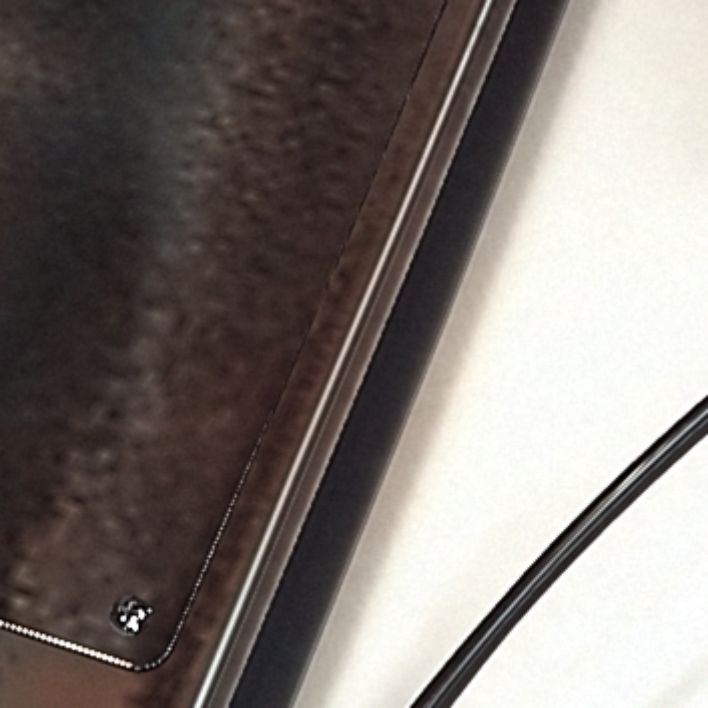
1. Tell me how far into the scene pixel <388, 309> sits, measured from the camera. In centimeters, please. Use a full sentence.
The picture puts pixel <388, 309> at a depth of 39.4 cm.
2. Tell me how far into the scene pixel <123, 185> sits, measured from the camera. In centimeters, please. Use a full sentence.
The picture puts pixel <123, 185> at a depth of 39.9 cm.
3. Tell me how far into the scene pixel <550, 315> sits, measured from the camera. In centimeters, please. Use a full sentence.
The picture puts pixel <550, 315> at a depth of 41.9 cm.
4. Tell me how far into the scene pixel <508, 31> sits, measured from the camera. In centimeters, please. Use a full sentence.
The picture puts pixel <508, 31> at a depth of 42.3 cm.
